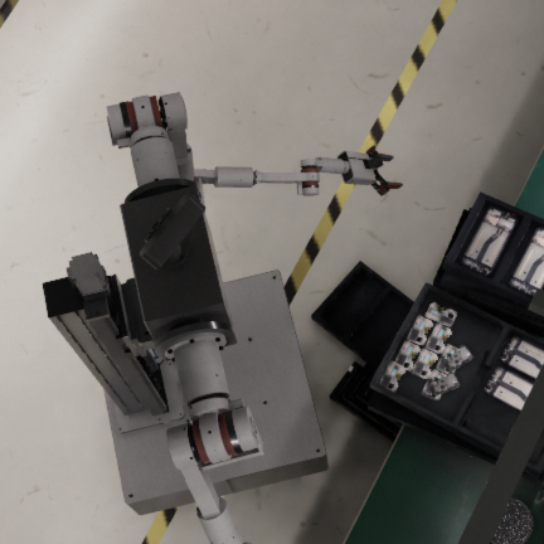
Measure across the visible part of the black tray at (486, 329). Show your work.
Physical size ≈ 29.2 cm
Edge pixels: (433, 421), (489, 313)
Apparent size = √((489 - 433)² + (421 - 313)²) = 122 px
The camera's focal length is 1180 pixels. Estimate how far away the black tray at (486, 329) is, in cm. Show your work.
Depth = focal length × physical size / apparent size = 1180 × 29.2 / 122 = 282.4 cm
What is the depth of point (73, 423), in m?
3.71
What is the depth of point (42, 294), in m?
3.88
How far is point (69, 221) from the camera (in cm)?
396.4
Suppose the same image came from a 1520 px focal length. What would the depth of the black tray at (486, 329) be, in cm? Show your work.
Depth = focal length × physical size / apparent size = 1520 × 29.2 / 122 = 363.8 cm
